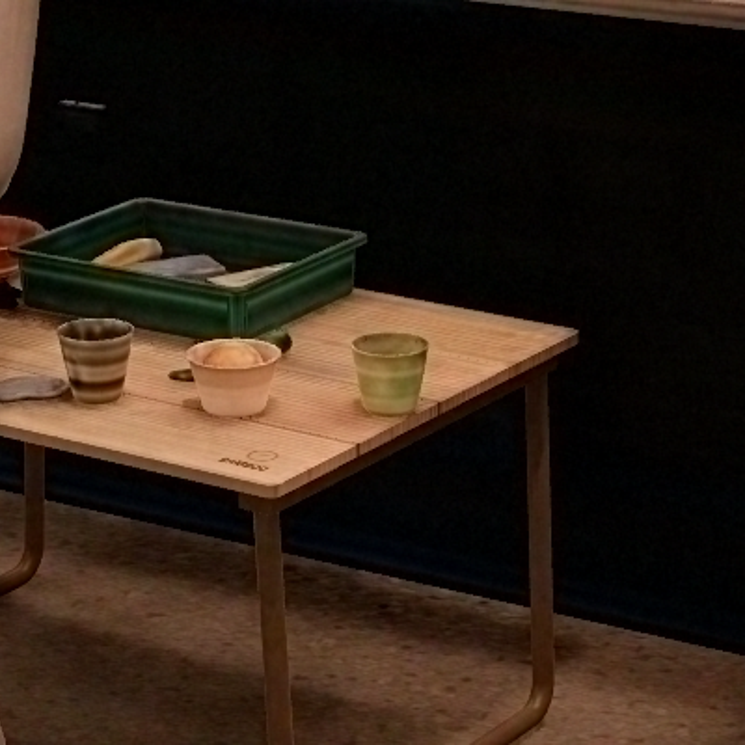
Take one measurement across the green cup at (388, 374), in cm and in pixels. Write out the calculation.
Actual size ≈ 6.8 cm
Edges: (356, 374), (424, 374)
Apparent size = 424 − 356 = 68 px
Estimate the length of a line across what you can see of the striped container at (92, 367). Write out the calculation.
Actual size ≈ 6.6 cm
Edges: (63, 361), (128, 361)
Apparent size = 128 − 63 = 65 px
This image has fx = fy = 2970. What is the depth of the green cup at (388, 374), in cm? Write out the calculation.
Depth = focal length × actual size ÷ apparent size = 2970 × 6.8 ÷ 68 = 297.0 cm
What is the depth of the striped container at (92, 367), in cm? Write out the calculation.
Depth = focal length × actual size ÷ apparent size = 2970 × 6.6 ÷ 65 = 301.6 cm
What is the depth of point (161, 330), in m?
3.255
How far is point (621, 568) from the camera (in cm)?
357.5
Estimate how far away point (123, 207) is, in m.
3.503
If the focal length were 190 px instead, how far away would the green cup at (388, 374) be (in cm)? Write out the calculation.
Depth = focal length × actual size ÷ apparent size = 190 × 6.8 ÷ 68 = 19.0 cm
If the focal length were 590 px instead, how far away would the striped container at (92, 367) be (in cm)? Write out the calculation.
Depth = focal length × actual size ÷ apparent size = 590 × 6.6 ÷ 65 = 59.9 cm
